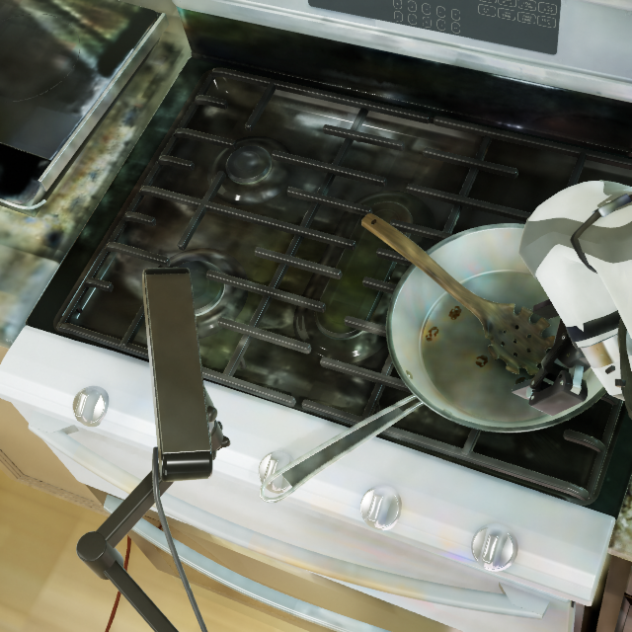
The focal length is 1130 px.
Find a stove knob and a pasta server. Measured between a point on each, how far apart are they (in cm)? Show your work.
Stove knob: at (494, 552), depth ≈ 116.6 cm
Pasta server: at (500, 317), depth ≈ 128.3 cm
Difference across the image ≈ 24.3 cm
Depth difference = 128.3 - 116.6 = 11.7 cm
Straight-line distance = sqrt(difference across the image^2 + depth difference^2) = sqrt(24.3^2 + 11.7^2) = 27.0 cm
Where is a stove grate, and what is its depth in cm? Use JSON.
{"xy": [447, 231], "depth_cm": 140.2}
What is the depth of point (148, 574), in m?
2.210
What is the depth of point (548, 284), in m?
0.883
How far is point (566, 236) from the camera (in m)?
0.800
